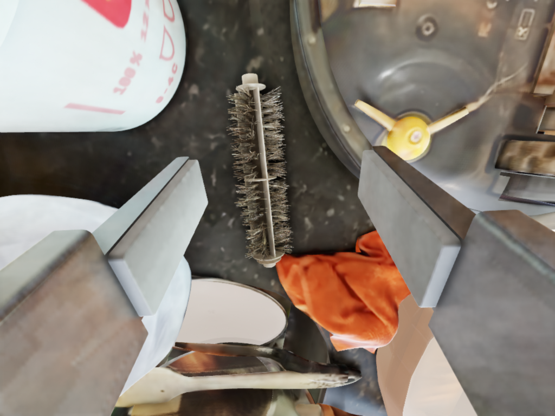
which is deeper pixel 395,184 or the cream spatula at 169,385 cream spatula at 169,385
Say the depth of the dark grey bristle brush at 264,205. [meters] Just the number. 0.228
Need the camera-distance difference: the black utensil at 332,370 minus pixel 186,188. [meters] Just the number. 0.206
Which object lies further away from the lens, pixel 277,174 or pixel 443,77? pixel 277,174
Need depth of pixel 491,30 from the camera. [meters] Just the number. 0.139
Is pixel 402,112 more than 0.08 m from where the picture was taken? yep
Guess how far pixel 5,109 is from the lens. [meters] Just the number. 0.112
